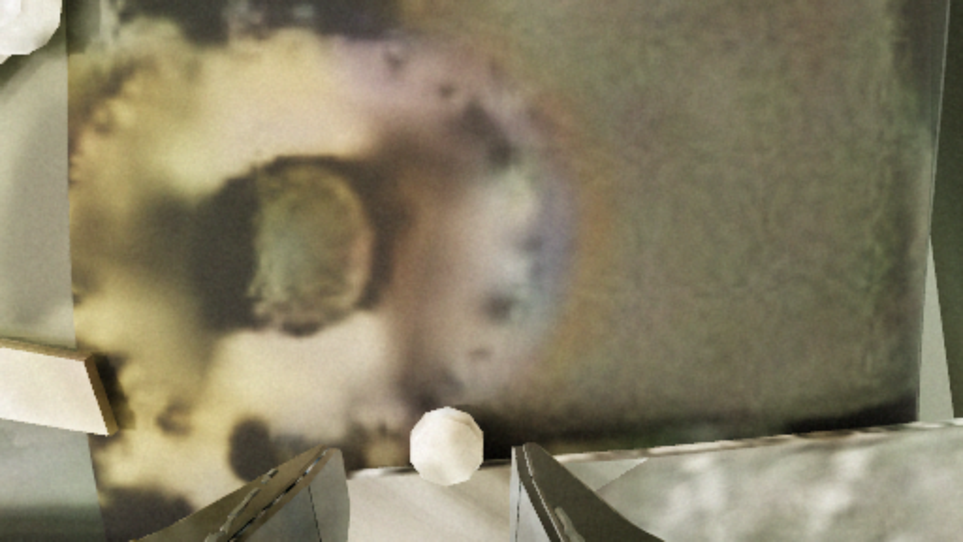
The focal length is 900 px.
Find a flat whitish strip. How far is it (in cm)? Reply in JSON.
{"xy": [79, 405], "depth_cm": 11.7}
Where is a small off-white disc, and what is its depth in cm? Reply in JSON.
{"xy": [446, 462], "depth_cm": 11.8}
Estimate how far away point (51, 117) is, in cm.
11.4
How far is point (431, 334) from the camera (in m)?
0.12
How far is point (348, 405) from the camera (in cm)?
12.2
